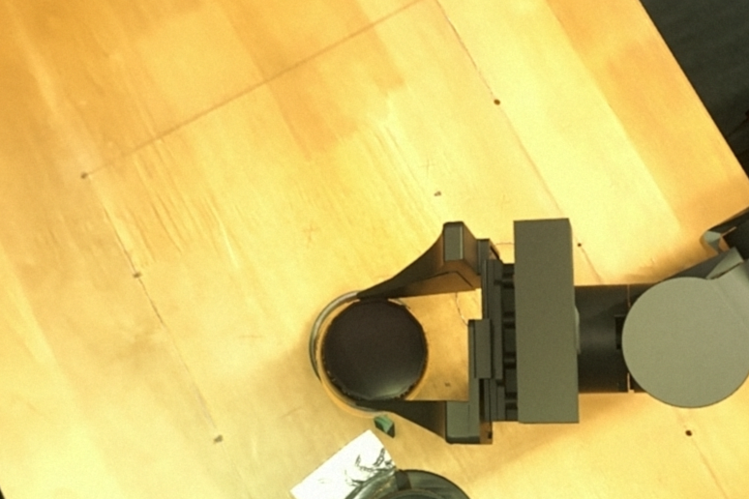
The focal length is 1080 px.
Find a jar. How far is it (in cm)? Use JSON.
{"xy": [355, 341], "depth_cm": 64.0}
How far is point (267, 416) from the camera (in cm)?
78.3
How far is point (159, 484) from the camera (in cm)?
77.0
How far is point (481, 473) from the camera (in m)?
0.780
